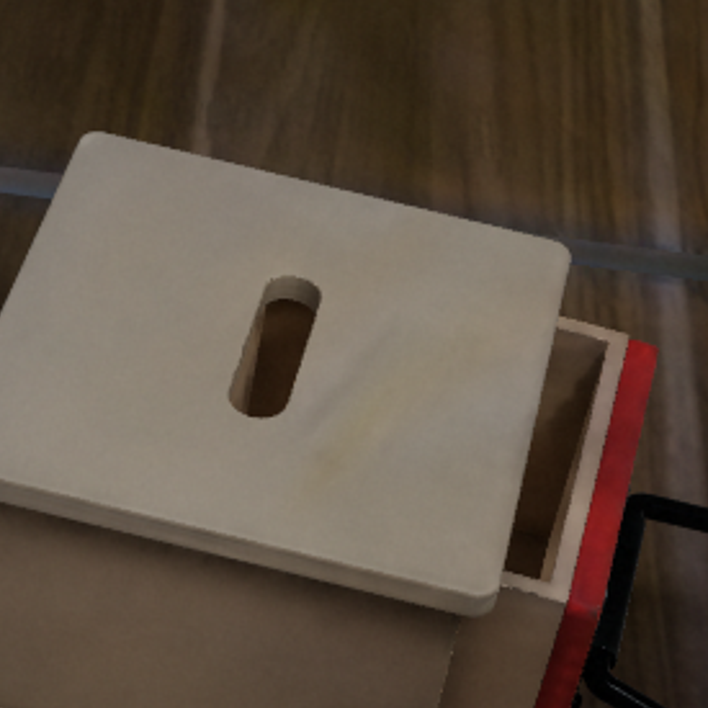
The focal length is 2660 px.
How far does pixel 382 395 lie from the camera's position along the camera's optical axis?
72.8cm

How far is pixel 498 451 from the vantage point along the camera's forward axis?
71.9cm

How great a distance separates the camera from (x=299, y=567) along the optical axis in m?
0.68

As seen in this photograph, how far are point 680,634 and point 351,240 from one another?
0.17 m

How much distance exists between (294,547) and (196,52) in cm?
37.6

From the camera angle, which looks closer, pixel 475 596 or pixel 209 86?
pixel 475 596

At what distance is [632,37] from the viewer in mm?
1066

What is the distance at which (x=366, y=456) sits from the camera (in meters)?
0.71

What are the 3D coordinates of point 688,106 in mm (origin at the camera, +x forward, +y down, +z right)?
(1037, -96, 130)

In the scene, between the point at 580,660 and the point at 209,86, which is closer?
the point at 580,660

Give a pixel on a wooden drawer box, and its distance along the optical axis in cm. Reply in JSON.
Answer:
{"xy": [356, 583], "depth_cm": 68.4}

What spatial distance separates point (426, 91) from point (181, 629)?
35.5 centimetres

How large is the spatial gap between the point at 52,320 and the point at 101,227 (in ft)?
0.14

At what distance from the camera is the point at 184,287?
749 mm

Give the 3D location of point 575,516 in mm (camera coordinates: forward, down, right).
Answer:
(722, 44, 60)

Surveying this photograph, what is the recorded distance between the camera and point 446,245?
779 millimetres

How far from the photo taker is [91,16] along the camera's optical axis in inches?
40.32
